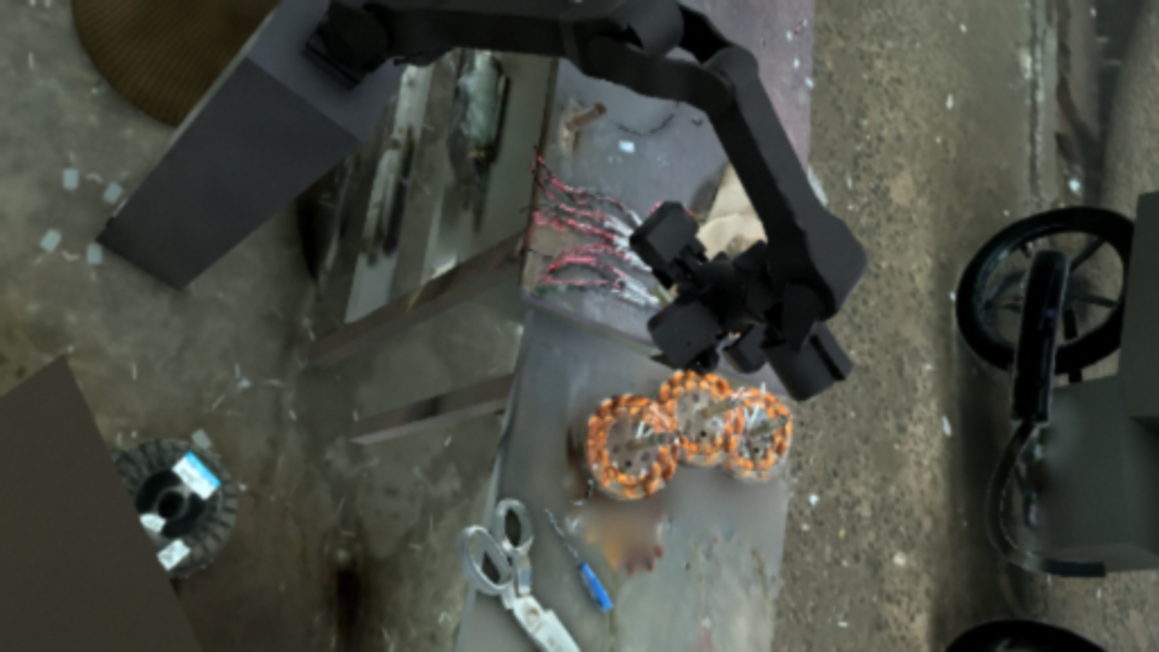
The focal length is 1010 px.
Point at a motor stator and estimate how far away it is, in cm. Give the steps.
Location: (628, 429)
Opposite edges: (628, 500), (639, 394)
Apparent span = √((639 - 628)² + (500 - 394)²) = 107 px
Actual span ≈ 12.3 cm
Depth = focal length × actual span / apparent span = 1010 × 12.3 / 107 = 116.1 cm
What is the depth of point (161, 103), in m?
1.575
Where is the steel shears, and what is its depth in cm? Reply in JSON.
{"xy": [539, 630], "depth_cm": 107.3}
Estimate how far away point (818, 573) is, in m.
2.662
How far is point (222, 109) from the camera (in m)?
1.084
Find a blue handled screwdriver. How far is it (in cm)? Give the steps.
Location: (594, 582)
Opposite edges: (549, 511), (608, 611)
Apparent span = √((608 - 549)² + (611 - 511)²) = 116 px
Actual span ≈ 13.2 cm
Depth = focal length × actual span / apparent span = 1010 × 13.2 / 116 = 114.9 cm
